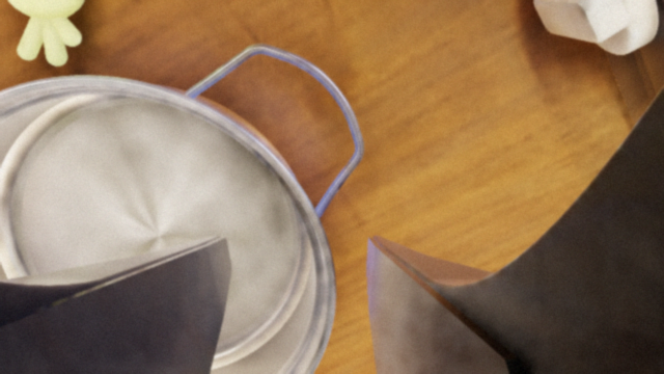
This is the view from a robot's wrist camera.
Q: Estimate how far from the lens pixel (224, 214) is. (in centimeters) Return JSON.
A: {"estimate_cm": 14.9}
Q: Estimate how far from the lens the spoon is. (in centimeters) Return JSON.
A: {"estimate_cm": 12.5}
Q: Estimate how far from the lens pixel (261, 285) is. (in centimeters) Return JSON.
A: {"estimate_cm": 15.7}
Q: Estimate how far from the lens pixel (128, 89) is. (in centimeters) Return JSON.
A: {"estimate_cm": 11.2}
